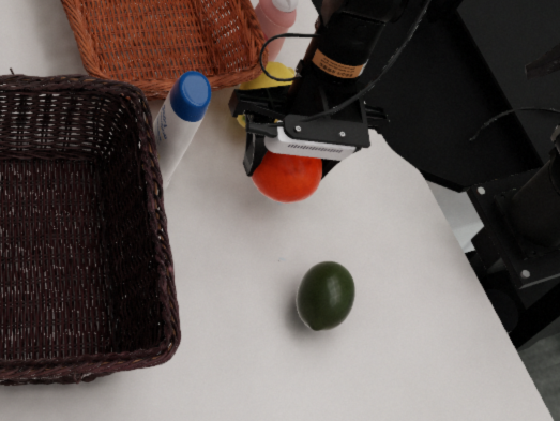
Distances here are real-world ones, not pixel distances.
distance between the spot at (426, 221) and the spot at (149, 272) ... 0.38 metres
camera-nearest of the dark brown wicker basket at (156, 296) and the spot at (557, 12) ... The dark brown wicker basket at (156, 296)
the spot at (516, 88) distance to camera ... 1.48 metres
Distance (the dark brown wicker basket at (156, 296), the dark green fruit at (331, 282)) ... 0.19 metres
the dark green fruit at (331, 282) depth value ... 1.20 metres
the spot at (342, 371)–the orange brown wicker basket at (88, 58) distance ... 0.41 metres
depth at the orange brown wicker basket at (88, 58) ... 1.22 metres
